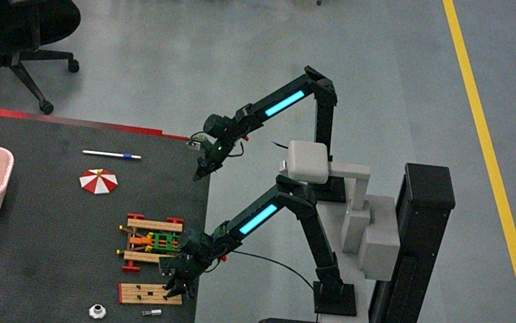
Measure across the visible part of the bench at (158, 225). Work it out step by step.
True span ≈ 16.3 cm
Endpoints: (128, 222), (181, 228)
Apparent span = sqrt((181 - 128)^2 + (228 - 222)^2) = 53 px
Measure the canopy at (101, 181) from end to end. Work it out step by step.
True span ≈ 11.2 cm
Endpoints: (80, 183), (116, 180)
Apparent span = sqrt((116 - 80)^2 + (183 - 180)^2) = 36 px
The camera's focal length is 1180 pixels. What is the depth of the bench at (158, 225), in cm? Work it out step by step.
Depth = focal length * true span / apparent span = 1180 * 16.3 / 53 = 362.9 cm
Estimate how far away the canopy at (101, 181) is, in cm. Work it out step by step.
Depth = focal length * true span / apparent span = 1180 * 11.2 / 36 = 367.1 cm
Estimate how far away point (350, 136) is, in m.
5.44
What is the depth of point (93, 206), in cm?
362.7
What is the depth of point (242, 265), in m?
4.67
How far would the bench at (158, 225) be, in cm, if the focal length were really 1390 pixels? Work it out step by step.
Depth = focal length * true span / apparent span = 1390 * 16.3 / 53 = 427.5 cm
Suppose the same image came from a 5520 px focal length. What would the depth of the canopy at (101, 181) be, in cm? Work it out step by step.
Depth = focal length * true span / apparent span = 5520 * 11.2 / 36 = 1717.3 cm
